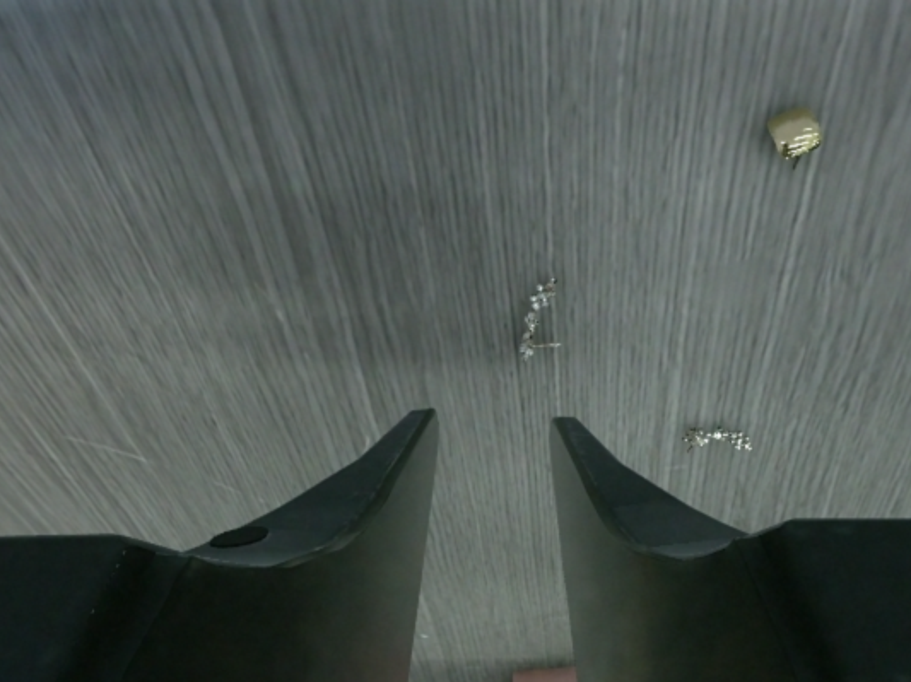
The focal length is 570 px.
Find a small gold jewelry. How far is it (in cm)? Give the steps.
Pixel: (790, 135)
Opposite edges: (786, 111), (805, 153)
Apparent size = √((805 − 786)² + (153 − 111)²) = 46 px
Actual size ≈ 1.2 cm
Depth = focal length × actual size / apparent size = 570 × 1.2 / 46 = 14.9 cm
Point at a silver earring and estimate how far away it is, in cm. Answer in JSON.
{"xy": [739, 440], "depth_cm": 20.2}
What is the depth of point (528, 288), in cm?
17.1
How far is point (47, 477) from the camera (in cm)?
22.0
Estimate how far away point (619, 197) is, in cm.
15.5
